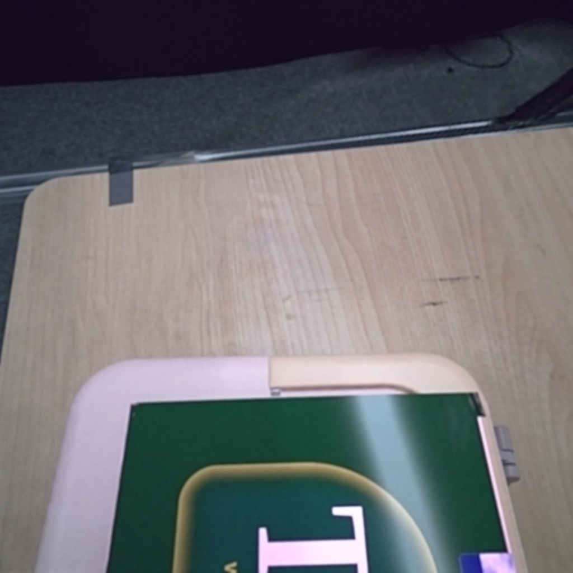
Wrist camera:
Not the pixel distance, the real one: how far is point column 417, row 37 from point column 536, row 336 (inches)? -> about 57.6 in
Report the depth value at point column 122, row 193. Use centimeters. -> about 48.5 cm
